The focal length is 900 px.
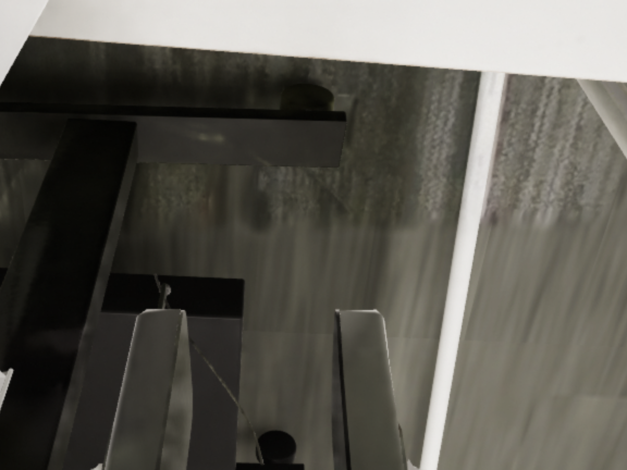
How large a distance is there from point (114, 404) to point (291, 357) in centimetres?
34.2

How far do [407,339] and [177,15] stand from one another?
126.9cm

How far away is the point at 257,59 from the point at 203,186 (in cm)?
22.2

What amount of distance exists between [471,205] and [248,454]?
679mm

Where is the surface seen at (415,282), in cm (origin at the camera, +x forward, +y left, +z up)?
(146.8, -16.5, -7.7)

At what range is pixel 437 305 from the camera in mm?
1498

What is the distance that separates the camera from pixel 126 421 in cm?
10.9

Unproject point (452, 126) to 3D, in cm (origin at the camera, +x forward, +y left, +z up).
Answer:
(130.5, -20.0, 15.6)

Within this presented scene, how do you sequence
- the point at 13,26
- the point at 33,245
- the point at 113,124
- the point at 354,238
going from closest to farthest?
1. the point at 13,26
2. the point at 33,245
3. the point at 113,124
4. the point at 354,238

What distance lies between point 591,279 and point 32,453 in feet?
3.372

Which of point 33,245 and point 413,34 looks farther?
point 33,245

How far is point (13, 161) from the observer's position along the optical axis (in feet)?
4.301

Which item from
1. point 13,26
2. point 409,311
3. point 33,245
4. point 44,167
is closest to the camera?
point 13,26

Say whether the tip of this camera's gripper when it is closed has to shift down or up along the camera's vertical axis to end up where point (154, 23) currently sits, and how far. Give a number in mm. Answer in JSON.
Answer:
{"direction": "up", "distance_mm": 93}

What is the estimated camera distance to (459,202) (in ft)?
4.533

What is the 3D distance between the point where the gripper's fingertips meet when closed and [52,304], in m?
0.762

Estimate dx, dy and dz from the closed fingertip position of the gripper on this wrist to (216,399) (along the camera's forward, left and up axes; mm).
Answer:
(1201, 137, -227)

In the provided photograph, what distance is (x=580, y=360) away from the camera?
1582 mm

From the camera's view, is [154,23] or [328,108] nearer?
[154,23]

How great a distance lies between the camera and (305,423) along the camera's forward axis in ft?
5.419

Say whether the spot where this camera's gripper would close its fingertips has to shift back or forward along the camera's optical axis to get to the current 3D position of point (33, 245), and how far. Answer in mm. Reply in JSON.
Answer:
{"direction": "forward", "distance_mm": 793}

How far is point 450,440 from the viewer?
1.689 metres

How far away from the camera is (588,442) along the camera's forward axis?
1704 mm

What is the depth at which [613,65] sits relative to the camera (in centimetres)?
33.2

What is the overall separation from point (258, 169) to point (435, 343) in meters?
0.458

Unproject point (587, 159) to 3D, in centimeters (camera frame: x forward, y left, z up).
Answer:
(134.5, -40.4, 11.2)
